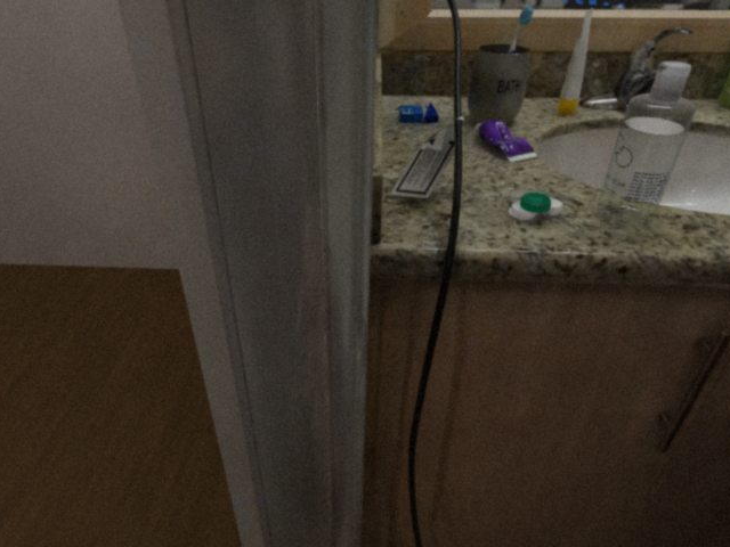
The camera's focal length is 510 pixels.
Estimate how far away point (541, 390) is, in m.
0.651
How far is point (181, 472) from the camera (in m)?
1.238
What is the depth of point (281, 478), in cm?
66.6
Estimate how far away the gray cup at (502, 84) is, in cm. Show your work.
Actual size ~ 8.3 cm
Opposite edges: (471, 80), (525, 87)
Apparent size = sqrt((525 - 471)**2 + (87 - 80)**2) = 54 px
Depth = focal length * actual size / apparent size = 510 * 8.3 / 54 = 78.4 cm
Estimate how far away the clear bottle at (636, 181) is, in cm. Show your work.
Actual size ~ 12.7 cm
Opposite edges: (622, 225), (663, 101)
Apparent size = sqrt((663 - 622)**2 + (225 - 101)**2) = 131 px
Depth = focal length * actual size / apparent size = 510 * 12.7 / 131 = 49.4 cm
